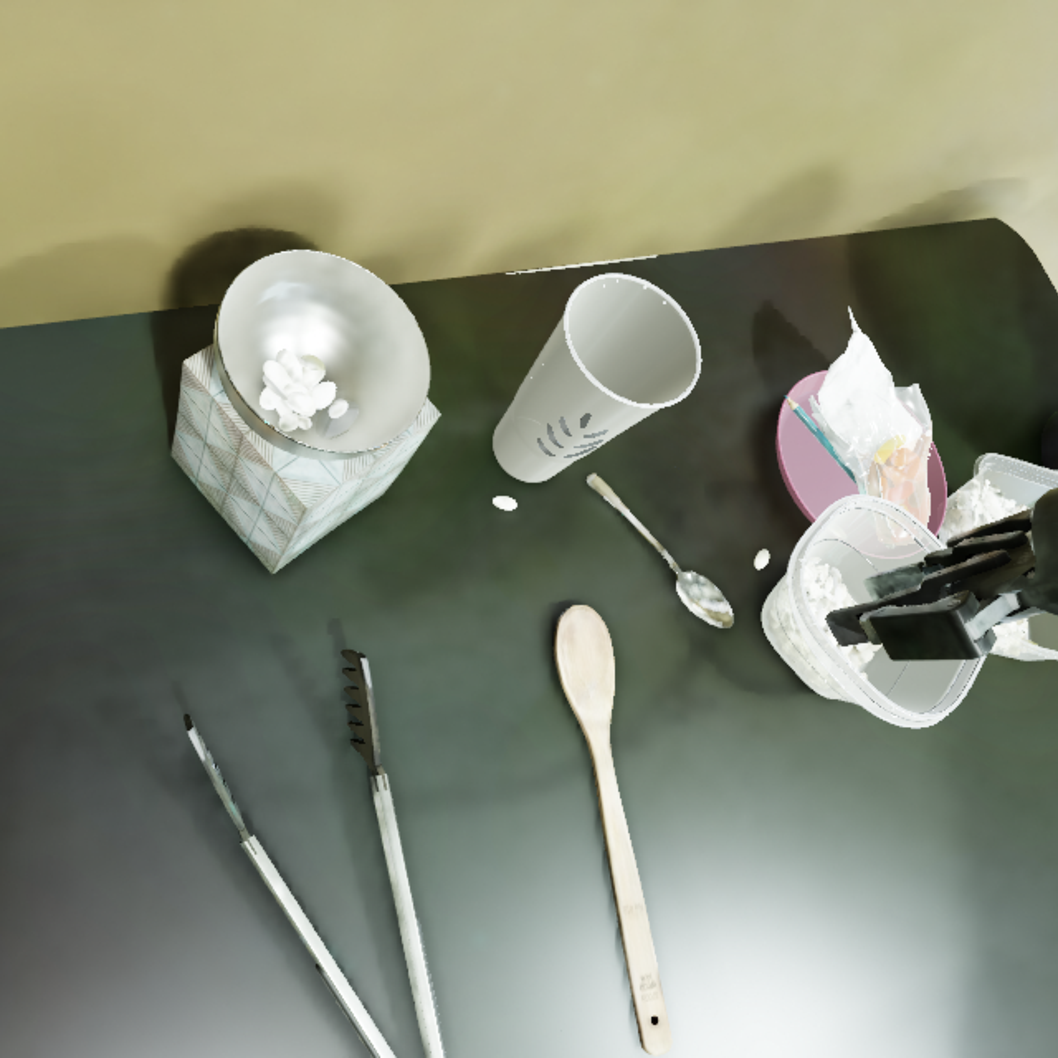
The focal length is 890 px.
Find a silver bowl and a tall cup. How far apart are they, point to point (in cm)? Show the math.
Silver bowl: pixel (376, 372), depth: about 53.6 cm
Tall cup: pixel (614, 351), depth: about 64.0 cm
Gap across the image: about 16.8 cm
Depth gap = 64.0 - 53.6 = 10.4 cm
Total distance = sqrt(gap across the image^2 + depth gap^2) = sqrt(16.8^2 + 10.4^2) = 19.8 cm
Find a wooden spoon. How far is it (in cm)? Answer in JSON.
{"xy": [595, 691], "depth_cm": 65.4}
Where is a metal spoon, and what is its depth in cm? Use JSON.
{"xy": [719, 609], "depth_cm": 71.7}
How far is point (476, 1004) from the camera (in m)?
0.563
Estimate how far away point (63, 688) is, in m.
0.548
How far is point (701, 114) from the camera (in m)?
0.648
